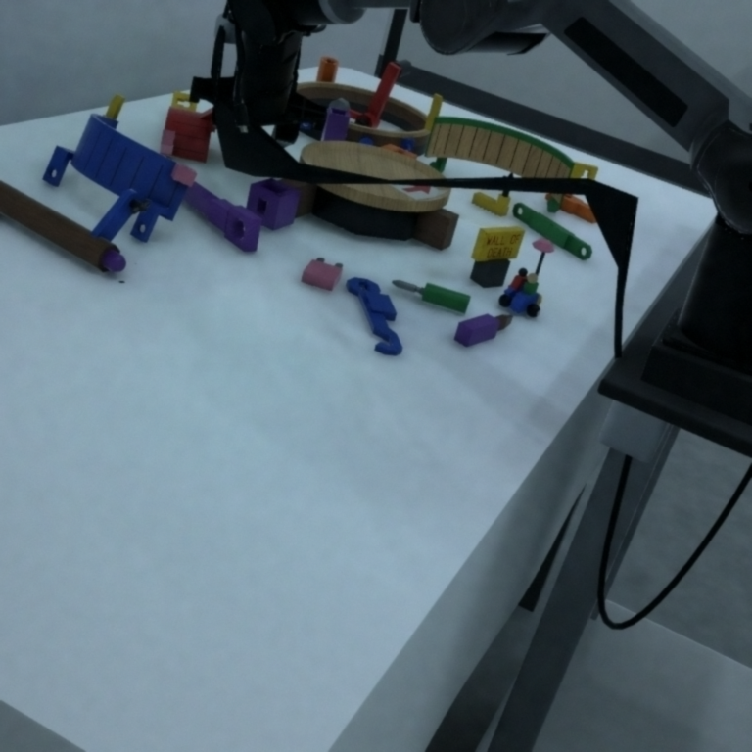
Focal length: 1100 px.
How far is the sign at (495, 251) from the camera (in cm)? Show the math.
Real size: about 6.1 cm
Endpoints: (484, 287), (503, 227)
Apparent size = sqrt((503 - 484)^2 + (287 - 227)^2) = 63 px
Distance = focal length * real size / apparent size = 1100 * 6.1 / 63 = 106.5 cm
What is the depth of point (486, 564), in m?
0.784
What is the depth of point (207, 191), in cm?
107.5
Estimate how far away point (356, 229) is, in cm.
111.9
